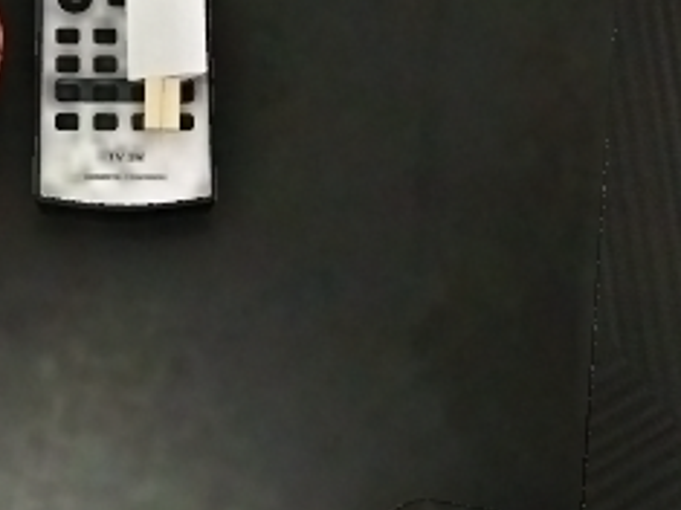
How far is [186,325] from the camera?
35.0 cm

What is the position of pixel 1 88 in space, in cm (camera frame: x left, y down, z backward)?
(9.9, -4.9, -36.2)

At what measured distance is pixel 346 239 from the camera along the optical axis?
0.366m

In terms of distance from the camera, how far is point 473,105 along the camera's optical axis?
0.387 metres

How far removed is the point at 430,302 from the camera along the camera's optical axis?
365 mm

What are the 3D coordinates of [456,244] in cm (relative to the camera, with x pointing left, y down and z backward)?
(-3.2, -0.3, -37.1)

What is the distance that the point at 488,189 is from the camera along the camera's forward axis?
379 mm

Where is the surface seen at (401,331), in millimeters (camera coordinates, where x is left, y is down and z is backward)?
(-16, 21, -360)

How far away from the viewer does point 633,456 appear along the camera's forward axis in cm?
124.2

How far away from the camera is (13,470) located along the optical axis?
329 mm

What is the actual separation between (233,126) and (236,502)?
0.108m

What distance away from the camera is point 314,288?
0.360 metres

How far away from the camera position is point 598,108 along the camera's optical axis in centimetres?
39.3
